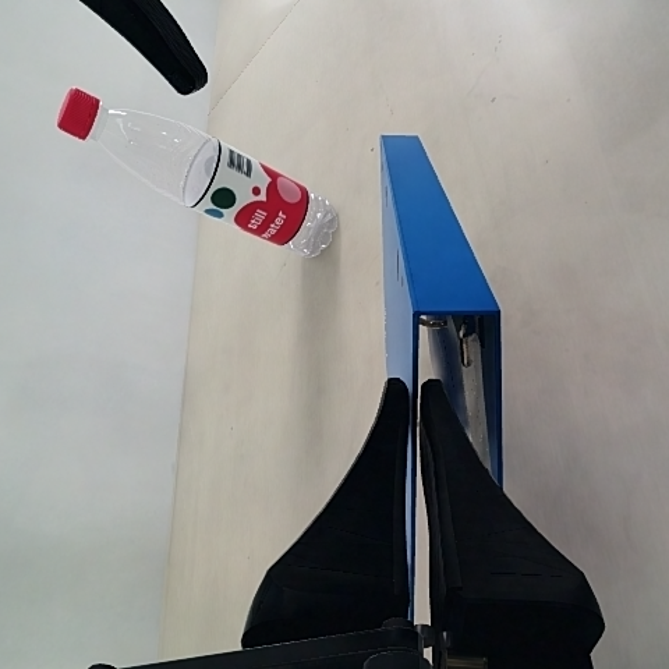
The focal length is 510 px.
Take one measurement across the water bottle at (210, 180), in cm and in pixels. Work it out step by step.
Real size: about 6.1 cm
Opposite edges: (196, 211), (228, 144)
Size in the image = sqrt((228 - 196)^2 + (211 - 144)^2) = 74 px
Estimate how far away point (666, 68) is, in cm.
29.5
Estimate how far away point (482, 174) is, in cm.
37.7
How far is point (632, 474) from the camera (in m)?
0.254
